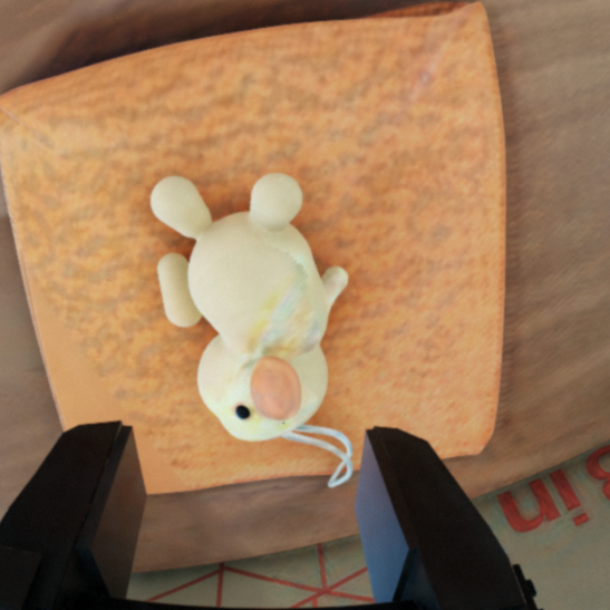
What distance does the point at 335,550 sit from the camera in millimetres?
202

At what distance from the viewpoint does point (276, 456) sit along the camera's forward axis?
0.17 metres

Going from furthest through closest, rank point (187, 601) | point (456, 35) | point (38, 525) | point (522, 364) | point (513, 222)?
point (187, 601) → point (522, 364) → point (513, 222) → point (456, 35) → point (38, 525)

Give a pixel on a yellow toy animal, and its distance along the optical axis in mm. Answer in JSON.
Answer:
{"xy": [252, 394], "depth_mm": 119}

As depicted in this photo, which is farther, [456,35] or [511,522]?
[511,522]

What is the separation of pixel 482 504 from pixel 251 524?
0.318 ft

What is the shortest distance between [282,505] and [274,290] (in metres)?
0.12

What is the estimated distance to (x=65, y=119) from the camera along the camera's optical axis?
117 millimetres

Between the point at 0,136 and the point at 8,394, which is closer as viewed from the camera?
the point at 0,136

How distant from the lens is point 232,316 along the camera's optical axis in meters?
0.11

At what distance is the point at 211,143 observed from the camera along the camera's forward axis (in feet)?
0.41

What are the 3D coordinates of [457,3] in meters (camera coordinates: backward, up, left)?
(-0.116, 0.080, -0.043)

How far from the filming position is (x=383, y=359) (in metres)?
0.16

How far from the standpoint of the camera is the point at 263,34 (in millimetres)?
113

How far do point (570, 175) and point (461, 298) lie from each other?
54 millimetres

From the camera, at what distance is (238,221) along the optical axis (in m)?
0.12

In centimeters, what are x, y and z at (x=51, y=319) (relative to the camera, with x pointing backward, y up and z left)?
(-14.5, -0.6, 7.9)

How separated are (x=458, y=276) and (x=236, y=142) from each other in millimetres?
75
